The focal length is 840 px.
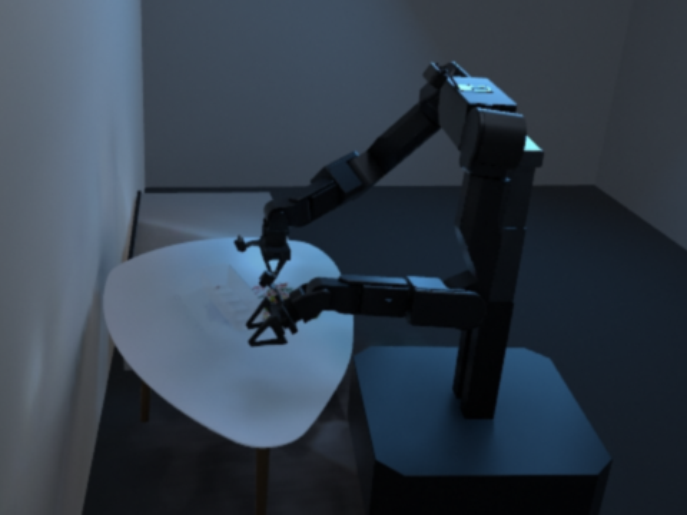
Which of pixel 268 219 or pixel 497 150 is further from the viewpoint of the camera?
pixel 268 219

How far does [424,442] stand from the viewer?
6.982 ft

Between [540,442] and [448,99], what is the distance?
2.963 feet

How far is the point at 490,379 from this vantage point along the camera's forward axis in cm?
219.3

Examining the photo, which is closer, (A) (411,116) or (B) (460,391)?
(A) (411,116)

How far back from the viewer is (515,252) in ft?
6.720

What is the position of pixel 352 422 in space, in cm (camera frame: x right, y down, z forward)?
(2.7, 47.9, 244.6)

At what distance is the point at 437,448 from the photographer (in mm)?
2111

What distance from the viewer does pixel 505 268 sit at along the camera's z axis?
2063mm

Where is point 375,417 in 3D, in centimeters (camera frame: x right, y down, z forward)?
(8.4, 41.9, 221.4)

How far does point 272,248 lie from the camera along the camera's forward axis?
2151mm

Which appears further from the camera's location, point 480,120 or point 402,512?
point 402,512

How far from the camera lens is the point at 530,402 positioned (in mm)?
2332

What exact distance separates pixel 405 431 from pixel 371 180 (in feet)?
2.205

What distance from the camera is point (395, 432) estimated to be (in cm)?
215.8

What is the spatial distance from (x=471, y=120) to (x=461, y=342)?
0.729 metres

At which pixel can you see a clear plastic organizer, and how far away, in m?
(213,289), 2.218 m

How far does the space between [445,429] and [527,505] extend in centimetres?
27.1
